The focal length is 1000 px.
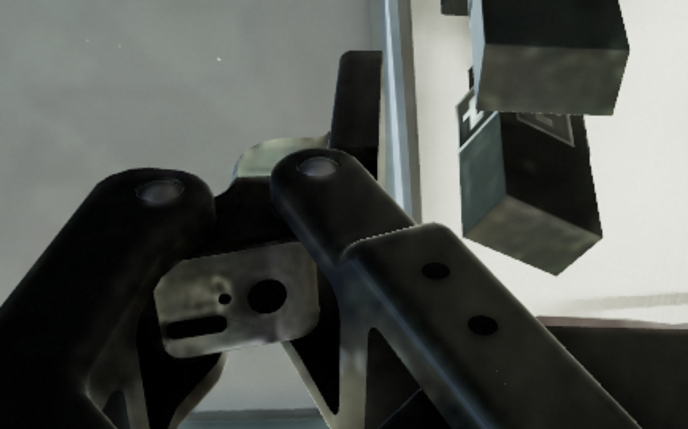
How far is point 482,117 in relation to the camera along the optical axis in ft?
0.852

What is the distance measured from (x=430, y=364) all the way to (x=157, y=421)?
0.044 metres

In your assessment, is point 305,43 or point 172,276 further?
point 305,43

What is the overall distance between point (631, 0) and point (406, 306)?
0.673 ft

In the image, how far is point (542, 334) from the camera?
8.8 centimetres

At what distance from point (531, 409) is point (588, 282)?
296mm

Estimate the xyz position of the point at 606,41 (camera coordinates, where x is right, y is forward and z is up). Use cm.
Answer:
(5.4, 20.1, 3.5)

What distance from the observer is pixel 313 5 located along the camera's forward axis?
0.274 meters

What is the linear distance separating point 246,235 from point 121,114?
0.201 metres

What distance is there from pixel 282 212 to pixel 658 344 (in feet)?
0.150

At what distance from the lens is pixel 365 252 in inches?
3.88

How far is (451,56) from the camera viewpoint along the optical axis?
28.9 centimetres

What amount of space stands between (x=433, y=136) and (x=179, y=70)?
0.080m

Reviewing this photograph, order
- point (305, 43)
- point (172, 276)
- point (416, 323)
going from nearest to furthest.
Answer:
point (416, 323), point (172, 276), point (305, 43)

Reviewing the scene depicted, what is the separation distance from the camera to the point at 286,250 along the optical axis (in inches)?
4.66

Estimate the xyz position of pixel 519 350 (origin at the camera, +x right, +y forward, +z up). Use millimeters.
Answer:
(15, 86, -12)

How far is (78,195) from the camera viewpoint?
33.7 centimetres

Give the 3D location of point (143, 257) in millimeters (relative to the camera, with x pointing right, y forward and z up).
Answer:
(-21, 107, -4)

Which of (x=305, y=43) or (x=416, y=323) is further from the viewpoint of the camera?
(x=305, y=43)

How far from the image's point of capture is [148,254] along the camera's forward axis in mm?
107

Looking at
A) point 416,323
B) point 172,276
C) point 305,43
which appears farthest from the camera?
point 305,43

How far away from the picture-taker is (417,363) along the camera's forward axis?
9.0 cm
